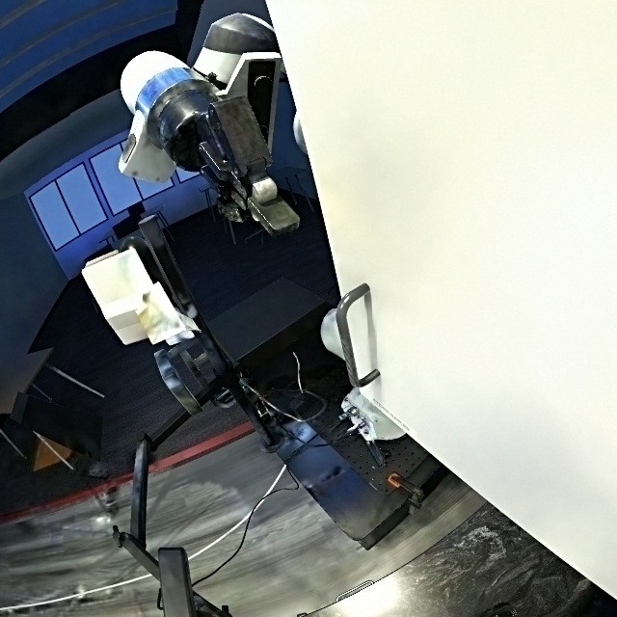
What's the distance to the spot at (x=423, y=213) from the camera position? 143 mm
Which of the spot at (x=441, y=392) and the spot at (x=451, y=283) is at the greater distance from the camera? The spot at (x=441, y=392)
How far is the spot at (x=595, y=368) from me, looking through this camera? 88 mm
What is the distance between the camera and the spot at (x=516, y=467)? 160 mm
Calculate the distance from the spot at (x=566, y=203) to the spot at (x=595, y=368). 73 mm
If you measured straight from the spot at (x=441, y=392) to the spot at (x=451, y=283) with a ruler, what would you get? 99 mm
